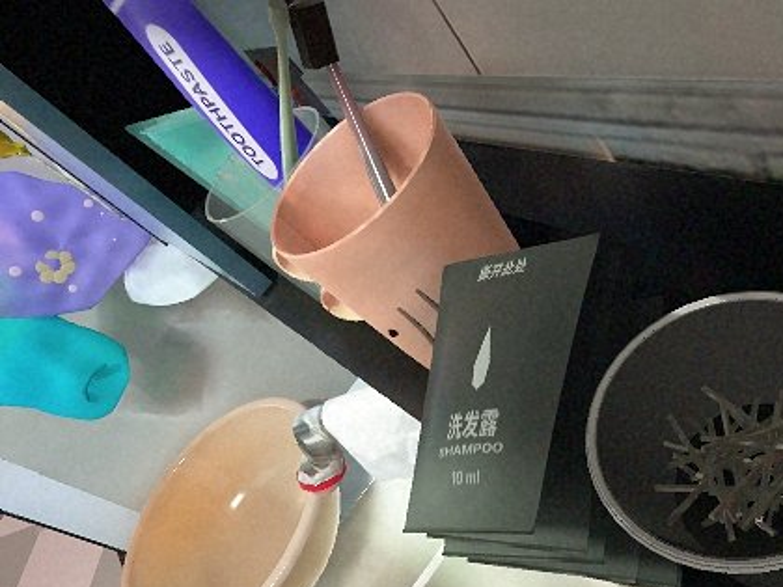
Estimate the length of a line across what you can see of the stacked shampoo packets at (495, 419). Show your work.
Actual size ~ 9.2 cm
Edges: (479, 532), (521, 249)
Size in the image = sqrt((521 - 479)**2 + (532 - 249)**2) = 286 px
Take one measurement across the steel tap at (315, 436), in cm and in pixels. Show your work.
Actual size ~ 4.6 cm
Edges: (305, 411), (327, 465)
Size in the image = sqrt((327 - 305)**2 + (465 - 411)**2) = 58 px
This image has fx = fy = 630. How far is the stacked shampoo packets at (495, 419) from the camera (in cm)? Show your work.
Distance from the camera = focal length * actual size / size in the image = 630 * 9.2 / 286 = 20.3 cm
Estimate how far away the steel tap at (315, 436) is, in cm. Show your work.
Distance from the camera = focal length * actual size / size in the image = 630 * 4.6 / 58 = 50.0 cm
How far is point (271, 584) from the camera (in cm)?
60.6
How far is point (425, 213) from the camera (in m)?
0.224
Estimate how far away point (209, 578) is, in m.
0.791
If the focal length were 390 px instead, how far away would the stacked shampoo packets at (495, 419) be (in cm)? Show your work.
Distance from the camera = focal length * actual size / size in the image = 390 * 9.2 / 286 = 12.5 cm
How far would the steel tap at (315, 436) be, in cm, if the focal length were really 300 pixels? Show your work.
Distance from the camera = focal length * actual size / size in the image = 300 * 4.6 / 58 = 23.8 cm
